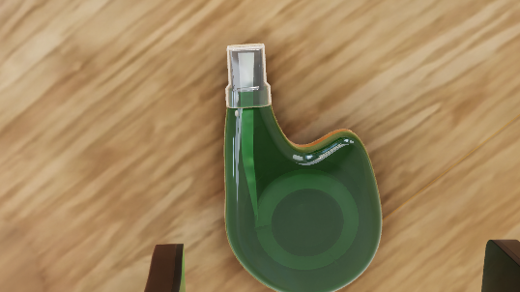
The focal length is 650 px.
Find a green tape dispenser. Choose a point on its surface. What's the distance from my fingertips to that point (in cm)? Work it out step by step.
Where the fingertips would meet: at (327, 263), depth ≈ 17.0 cm
Green tape dispenser: at (297, 219), depth ≈ 20.6 cm
Forward = object depth - fingertip depth = 20.6 - 17.0 = 3.6 cm
Right of the fingertips ≈ -0.4 cm
Down from the fingertips ≈ -0.8 cm
Distance = √(forward² + right² + down²) = √(3.6² + (-0.4)² + (-0.8)²) = 3.7 cm
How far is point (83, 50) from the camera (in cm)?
20.8
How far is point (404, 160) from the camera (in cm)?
22.0
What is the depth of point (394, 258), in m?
0.23
